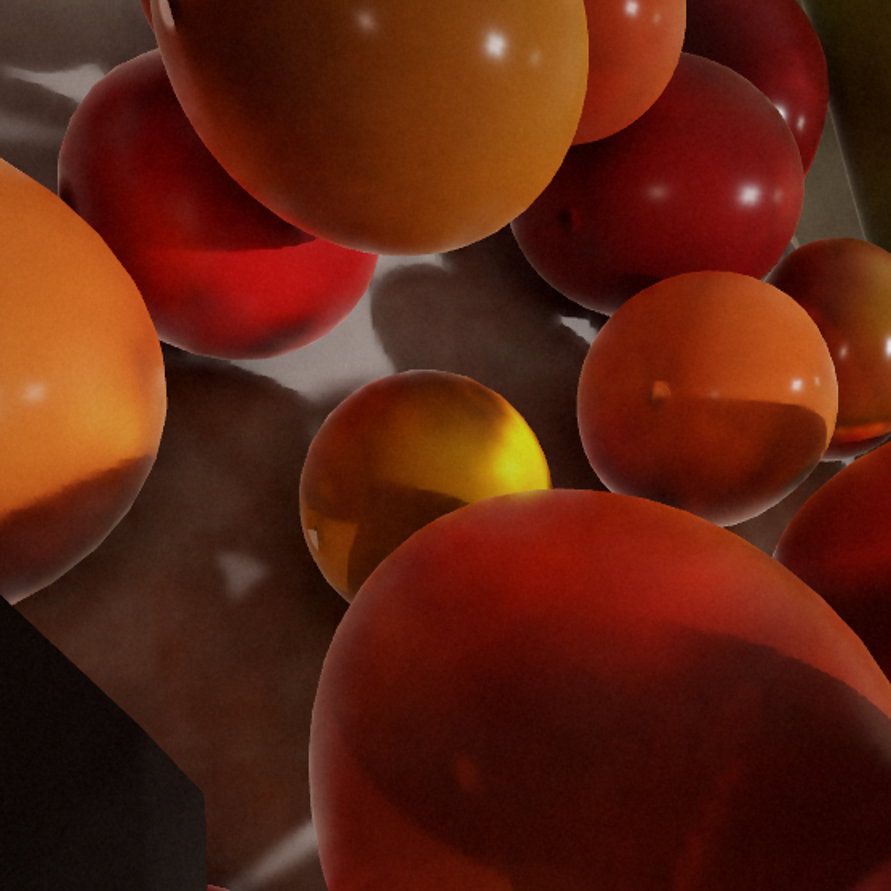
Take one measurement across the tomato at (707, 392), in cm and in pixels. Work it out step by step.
True size ≈ 6.0 cm
Opposite edges: (587, 354), (833, 432)
Size in the image = sqrt((833 - 587)^2 + (432 - 354)^2) = 258 px
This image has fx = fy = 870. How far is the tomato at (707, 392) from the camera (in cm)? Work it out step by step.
Distance from the camera = focal length * true size / size in the image = 870 * 6.0 / 258 = 20.2 cm
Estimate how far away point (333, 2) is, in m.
0.097
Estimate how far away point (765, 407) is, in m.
0.186
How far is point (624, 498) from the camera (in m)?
0.108
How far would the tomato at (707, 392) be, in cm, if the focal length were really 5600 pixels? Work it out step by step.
Distance from the camera = focal length * true size / size in the image = 5600 * 6.0 / 258 = 130.2 cm
